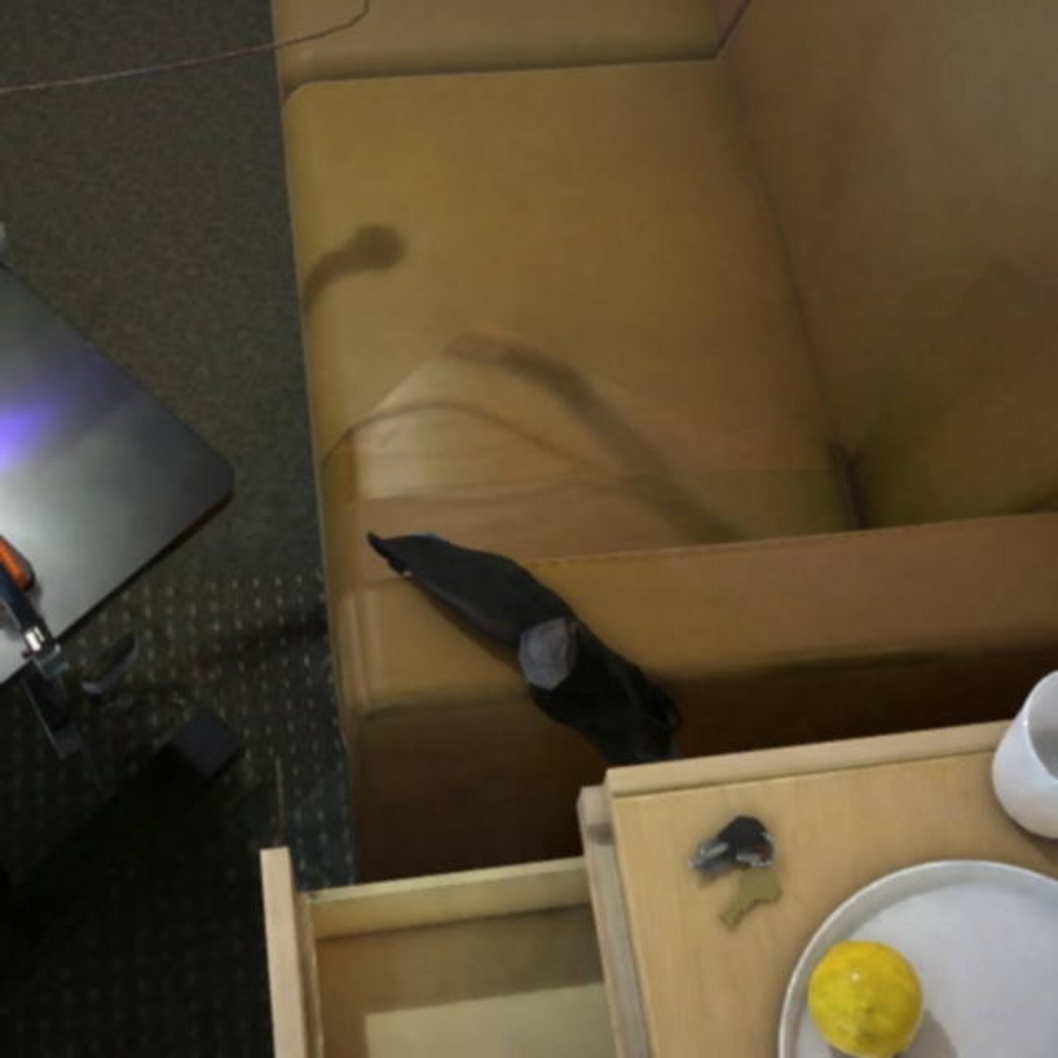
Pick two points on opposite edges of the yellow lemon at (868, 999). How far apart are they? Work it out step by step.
Actual span: about 6.8 cm
Edge pixels: (808, 999), (924, 999)
Span in the image = 924 - 808 = 116 px
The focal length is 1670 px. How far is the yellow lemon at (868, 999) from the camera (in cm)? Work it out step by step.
Depth = focal length * actual span / span in the image = 1670 * 6.8 / 116 = 97.9 cm
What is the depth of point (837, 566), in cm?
125.0
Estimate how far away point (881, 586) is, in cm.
124.5
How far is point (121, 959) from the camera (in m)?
1.759
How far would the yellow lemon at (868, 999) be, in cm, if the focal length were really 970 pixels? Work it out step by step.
Depth = focal length * actual span / span in the image = 970 * 6.8 / 116 = 56.9 cm
